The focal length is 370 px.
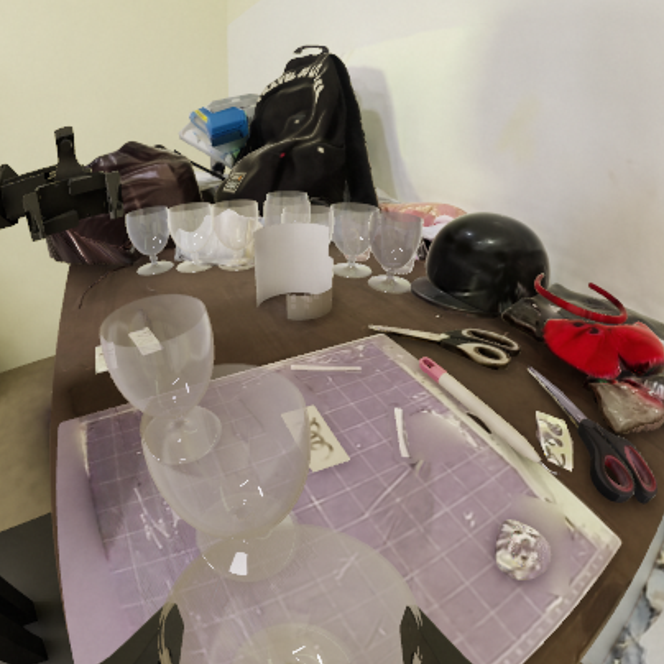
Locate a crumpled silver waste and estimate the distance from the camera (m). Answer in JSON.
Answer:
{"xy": [528, 562], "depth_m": 0.179}

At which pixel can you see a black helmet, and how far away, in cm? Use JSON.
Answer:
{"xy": [487, 283], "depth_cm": 46.9}

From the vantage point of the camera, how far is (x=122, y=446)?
25.5 centimetres

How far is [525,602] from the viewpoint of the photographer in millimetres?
163

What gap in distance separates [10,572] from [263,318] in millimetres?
836

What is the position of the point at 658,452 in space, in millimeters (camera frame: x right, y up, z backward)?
(337, -112, -266)

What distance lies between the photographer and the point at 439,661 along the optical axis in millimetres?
62

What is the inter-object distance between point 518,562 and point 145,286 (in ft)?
1.909

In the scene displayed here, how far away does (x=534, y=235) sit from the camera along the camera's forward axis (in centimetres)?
50.2

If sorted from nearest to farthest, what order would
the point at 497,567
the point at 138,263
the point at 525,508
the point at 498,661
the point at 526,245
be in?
the point at 498,661
the point at 497,567
the point at 525,508
the point at 526,245
the point at 138,263

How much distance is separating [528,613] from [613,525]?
0.376ft

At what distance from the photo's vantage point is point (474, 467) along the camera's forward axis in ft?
0.851

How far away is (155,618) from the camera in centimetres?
7.4

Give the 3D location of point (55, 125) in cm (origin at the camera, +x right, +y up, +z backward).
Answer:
(-123.5, 99.0, -120.3)

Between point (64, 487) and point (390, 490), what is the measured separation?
9.53 inches

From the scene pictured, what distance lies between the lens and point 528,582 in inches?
6.85

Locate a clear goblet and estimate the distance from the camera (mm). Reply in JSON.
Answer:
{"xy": [291, 595], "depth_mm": 127}

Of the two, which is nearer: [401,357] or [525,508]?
[525,508]

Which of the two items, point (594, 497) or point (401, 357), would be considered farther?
point (401, 357)

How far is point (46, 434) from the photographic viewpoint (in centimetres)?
117.0
